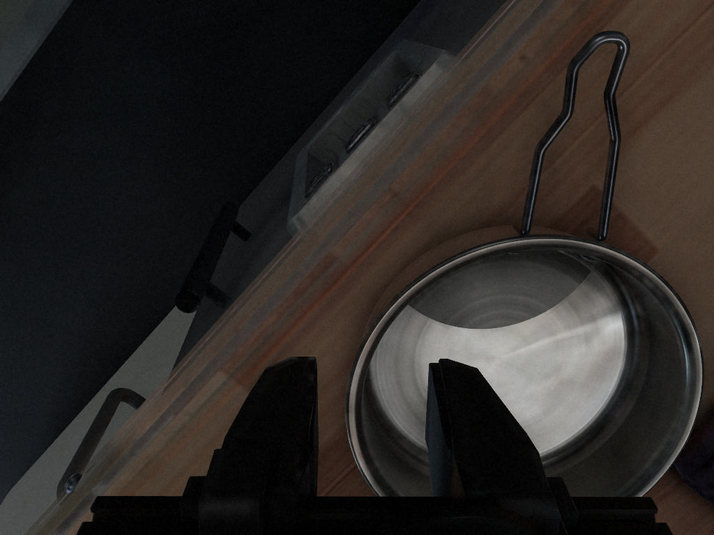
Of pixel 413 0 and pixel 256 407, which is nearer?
pixel 256 407

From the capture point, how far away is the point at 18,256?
730 millimetres

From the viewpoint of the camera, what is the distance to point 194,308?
33.8cm

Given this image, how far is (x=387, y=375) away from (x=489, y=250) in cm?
6.1

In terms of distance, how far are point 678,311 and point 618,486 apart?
0.194 feet

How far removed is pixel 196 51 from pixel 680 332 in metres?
0.593

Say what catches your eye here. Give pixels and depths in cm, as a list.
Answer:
- small silver saucepan (606, 394): 21.4 cm

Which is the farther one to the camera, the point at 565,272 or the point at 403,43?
the point at 403,43

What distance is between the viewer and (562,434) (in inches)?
8.62

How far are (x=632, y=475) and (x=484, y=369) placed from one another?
0.052 m

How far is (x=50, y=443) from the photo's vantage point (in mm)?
815

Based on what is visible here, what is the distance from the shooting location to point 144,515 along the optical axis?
11.9 centimetres

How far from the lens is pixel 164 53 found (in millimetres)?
665

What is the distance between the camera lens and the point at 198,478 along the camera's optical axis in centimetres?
12.1

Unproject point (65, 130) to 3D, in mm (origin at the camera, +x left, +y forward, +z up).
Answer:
(299, 686, 140)

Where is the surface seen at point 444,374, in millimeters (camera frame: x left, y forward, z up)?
(-19, 146, -23)

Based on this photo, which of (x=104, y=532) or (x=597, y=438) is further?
(x=597, y=438)

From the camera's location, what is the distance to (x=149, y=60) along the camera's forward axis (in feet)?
2.187
